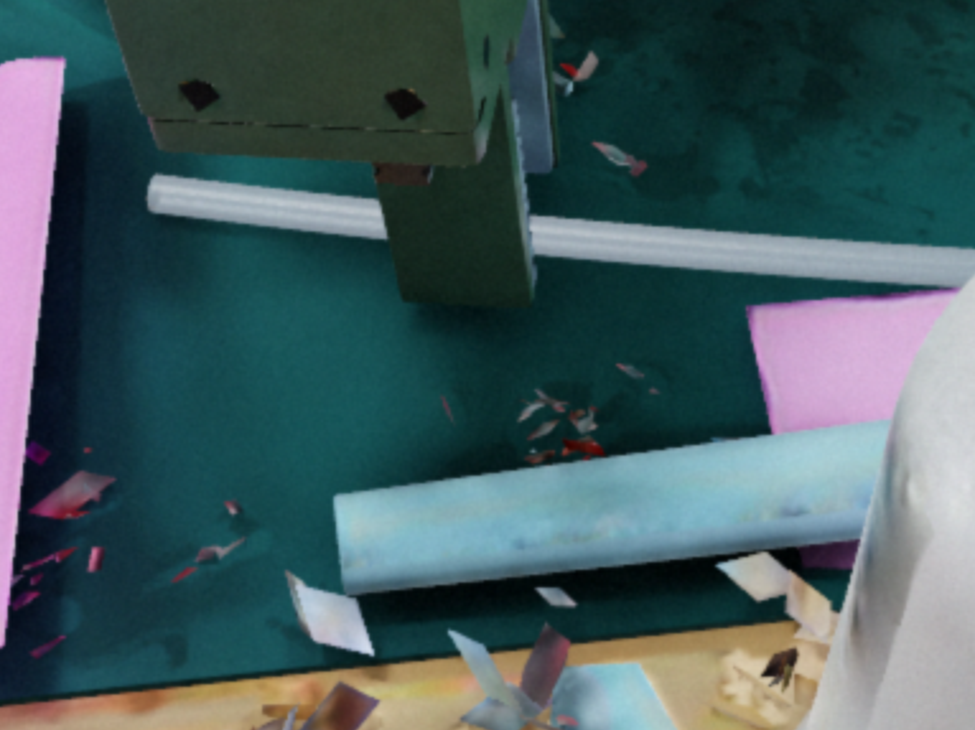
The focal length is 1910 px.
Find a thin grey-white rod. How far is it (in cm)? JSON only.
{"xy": [841, 260], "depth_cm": 35.5}
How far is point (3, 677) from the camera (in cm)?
30.3
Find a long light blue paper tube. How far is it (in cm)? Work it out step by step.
Location: (721, 479)
Edges: (610, 458), (624, 564)
Size in the image = √((624 - 610)² + (564 - 458)²) = 107 px
Physical size ≈ 1.7 cm
Distance = focal length × physical size / size in the image = 1910 × 1.7 / 107 = 30.3 cm
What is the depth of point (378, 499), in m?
0.306
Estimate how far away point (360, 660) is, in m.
0.307
